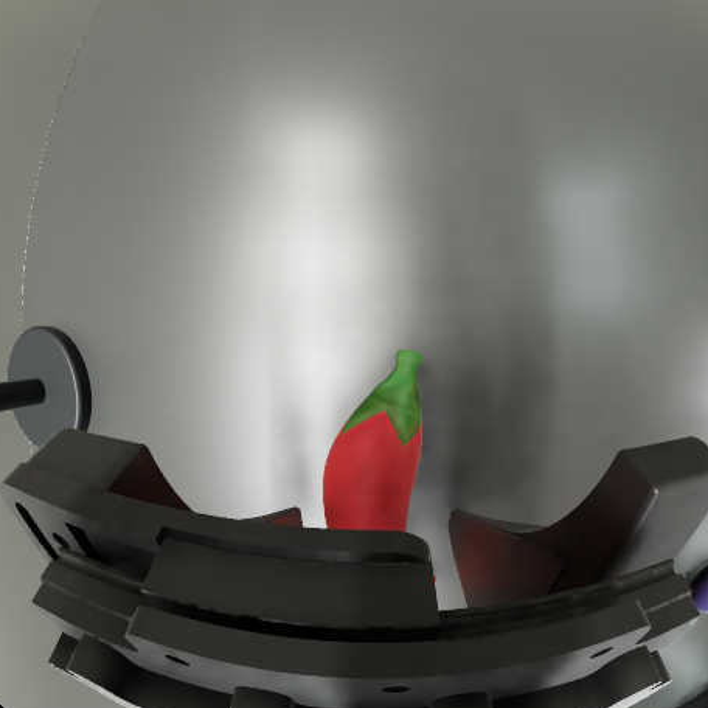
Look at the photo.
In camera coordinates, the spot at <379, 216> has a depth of 0.154 meters.
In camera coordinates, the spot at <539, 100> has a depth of 0.146 meters.
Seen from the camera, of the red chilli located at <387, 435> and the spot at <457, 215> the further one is the spot at <457, 215>.
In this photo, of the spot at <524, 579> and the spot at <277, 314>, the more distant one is the spot at <277, 314>.
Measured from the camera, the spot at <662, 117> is 0.140 meters away.
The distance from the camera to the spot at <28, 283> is 0.168 meters.
